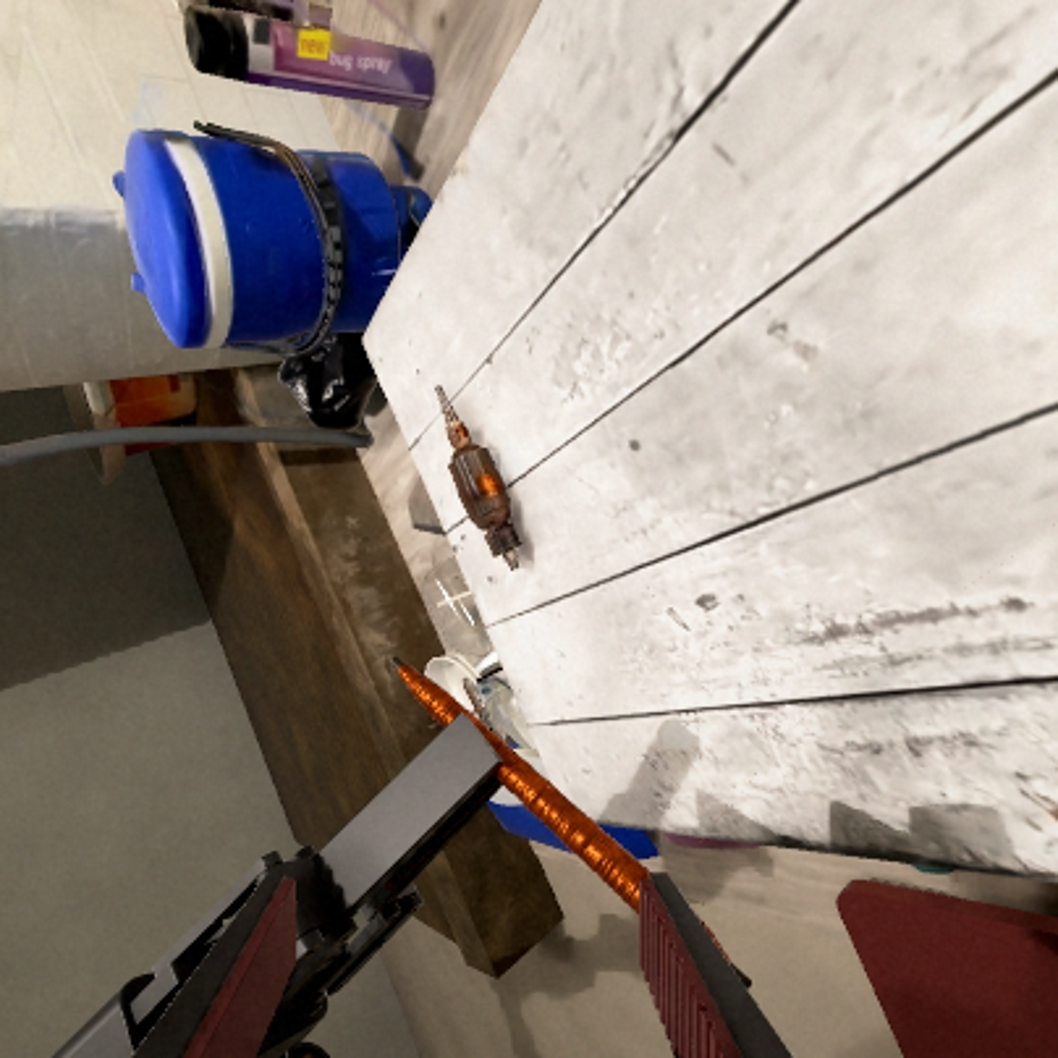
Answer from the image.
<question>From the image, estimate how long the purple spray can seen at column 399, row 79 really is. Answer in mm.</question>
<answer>241 mm</answer>
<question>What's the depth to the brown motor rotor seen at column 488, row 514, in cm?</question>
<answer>43.0 cm</answer>
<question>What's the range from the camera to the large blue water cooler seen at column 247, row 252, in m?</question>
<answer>0.692 m</answer>
